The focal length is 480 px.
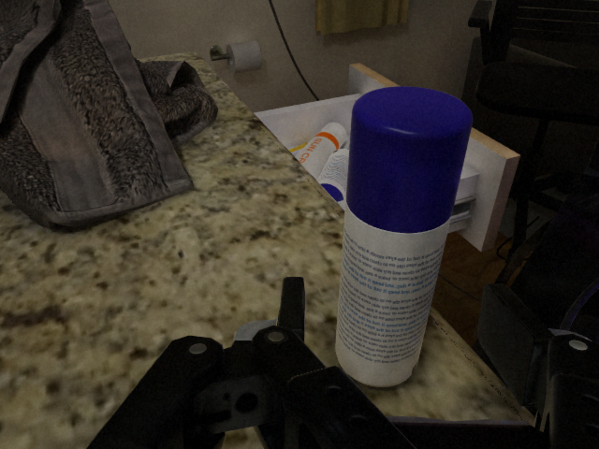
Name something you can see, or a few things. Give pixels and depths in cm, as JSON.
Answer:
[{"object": "white bottle", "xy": [387, 309], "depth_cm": 17.3}, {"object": "office chair", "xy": [557, 102], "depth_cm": 133.2}, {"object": "toilet paper", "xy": [253, 58], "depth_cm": 168.1}]

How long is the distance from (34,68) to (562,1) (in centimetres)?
165.1

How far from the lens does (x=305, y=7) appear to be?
1778mm

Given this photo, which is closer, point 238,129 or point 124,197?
point 124,197

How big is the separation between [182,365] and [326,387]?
3.4cm

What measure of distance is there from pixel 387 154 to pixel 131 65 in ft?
0.914

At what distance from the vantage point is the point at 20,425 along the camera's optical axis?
193mm

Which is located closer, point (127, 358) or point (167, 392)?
point (167, 392)

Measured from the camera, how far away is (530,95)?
137.3 cm

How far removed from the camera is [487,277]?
57.69 inches

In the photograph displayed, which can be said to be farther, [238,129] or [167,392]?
[238,129]

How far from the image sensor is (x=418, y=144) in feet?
0.443

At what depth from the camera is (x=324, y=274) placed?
0.263m

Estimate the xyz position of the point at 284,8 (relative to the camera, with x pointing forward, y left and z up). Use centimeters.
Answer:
(174.6, 5.6, 78.7)

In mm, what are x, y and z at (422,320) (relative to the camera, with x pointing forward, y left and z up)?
(183, -47, -37)

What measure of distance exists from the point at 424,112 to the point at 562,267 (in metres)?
0.365

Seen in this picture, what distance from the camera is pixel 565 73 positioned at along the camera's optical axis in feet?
4.981

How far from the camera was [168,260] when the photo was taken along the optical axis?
274 millimetres
